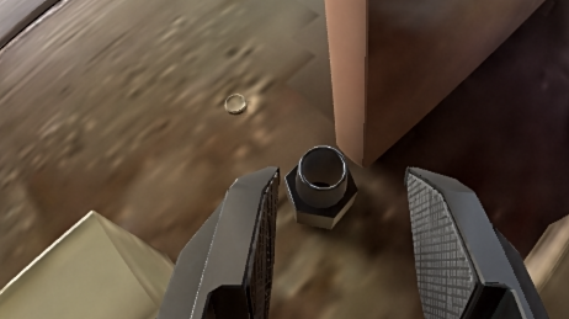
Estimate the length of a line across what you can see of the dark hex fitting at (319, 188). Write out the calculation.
Actual span ≈ 2.2 cm
Opposite edges: (289, 201), (352, 176)
Apparent span = √((352 - 289)² + (201 - 176)²) = 68 px
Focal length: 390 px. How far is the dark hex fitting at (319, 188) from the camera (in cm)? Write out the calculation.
Distance = focal length · actual span / apparent span = 390 · 2.2 / 68 = 12.6 cm
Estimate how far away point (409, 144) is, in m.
0.153
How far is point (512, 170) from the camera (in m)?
0.147
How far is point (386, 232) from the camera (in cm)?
13.8
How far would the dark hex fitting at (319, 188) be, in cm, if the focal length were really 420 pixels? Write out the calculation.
Distance = focal length · actual span / apparent span = 420 · 2.2 / 68 = 13.6 cm
